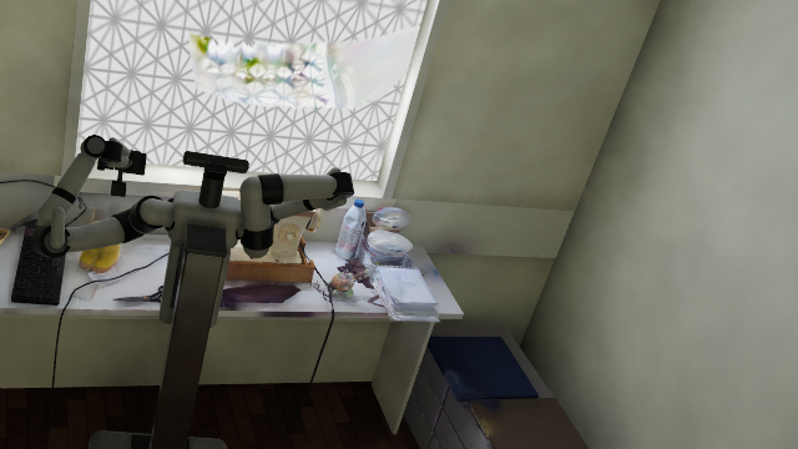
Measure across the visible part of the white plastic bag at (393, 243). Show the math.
Physical span ≈ 18.0 cm
Edges: (367, 237), (412, 248)
Apparent span = sqrt((412 - 367)^2 + (248 - 237)^2) = 46 px
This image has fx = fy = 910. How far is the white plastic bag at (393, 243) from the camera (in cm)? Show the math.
Depth = focal length * physical span / apparent span = 910 * 18.0 / 46 = 356.1 cm
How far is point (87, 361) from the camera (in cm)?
353.8
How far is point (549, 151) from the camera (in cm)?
370.3
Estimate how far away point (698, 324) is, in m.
3.201
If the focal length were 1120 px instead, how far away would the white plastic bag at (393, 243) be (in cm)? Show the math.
Depth = focal length * physical span / apparent span = 1120 * 18.0 / 46 = 438.3 cm
